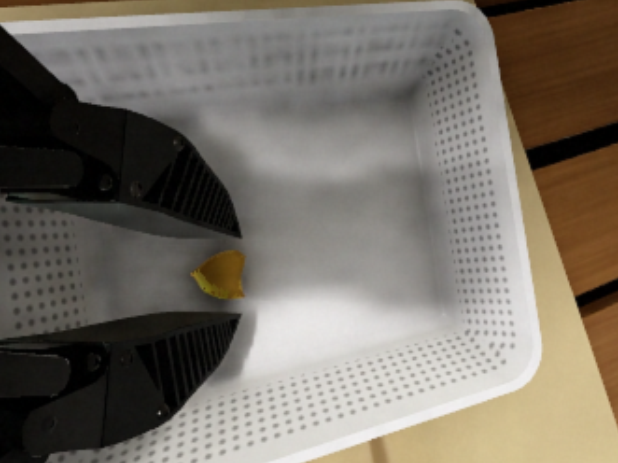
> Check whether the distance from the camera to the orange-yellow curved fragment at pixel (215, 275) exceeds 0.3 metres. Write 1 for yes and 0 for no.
0
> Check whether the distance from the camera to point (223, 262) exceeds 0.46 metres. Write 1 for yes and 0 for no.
0
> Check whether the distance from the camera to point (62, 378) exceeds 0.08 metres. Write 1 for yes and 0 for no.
1
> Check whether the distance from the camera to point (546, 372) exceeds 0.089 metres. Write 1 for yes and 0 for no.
1
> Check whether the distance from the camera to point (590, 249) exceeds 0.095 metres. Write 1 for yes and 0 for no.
1
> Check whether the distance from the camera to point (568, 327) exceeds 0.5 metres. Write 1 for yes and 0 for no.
0
